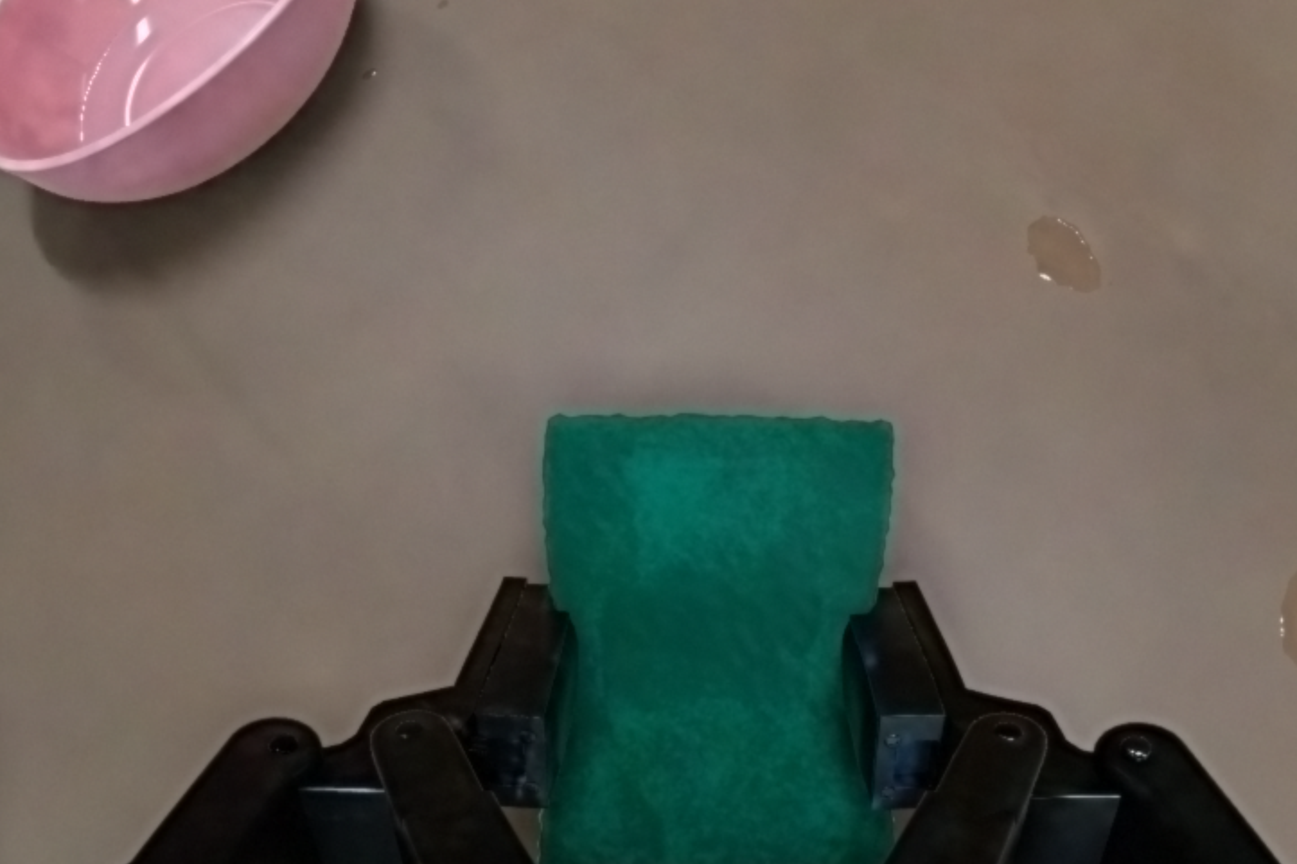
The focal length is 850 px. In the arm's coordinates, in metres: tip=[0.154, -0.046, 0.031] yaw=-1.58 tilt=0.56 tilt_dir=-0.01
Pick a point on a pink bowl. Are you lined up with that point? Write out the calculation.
Pink bowl: pixel (166, 6)
Where the gripper would land: (710, 613)
Error right in the picture ≈ -0.186 m
Error up in the picture ≈ 0.188 m
Picture right, in the arm's axes = (cos(yaw), sin(yaw)) = (cos(-1.58), sin(-1.58)) = (-0.009, -1.000)
Picture up, in the arm's axes = (-sin(yaw), cos(yaw)) = (1.000, -0.009)
Move = error right × picture right + error up × picture up = -0.186 × (-0.009, -1.000) + 0.188 × (1.000, -0.009) = (0.190, 0.184) m
Target = tip + move = (0.154, -0.046) + (0.190, 0.184) = (0.344, 0.138) m
Length of the move = √(0.190² + 0.184²) = 0.264 m
Lined up (within 0.02 m)? 0.264 ≥ 0.02, so no
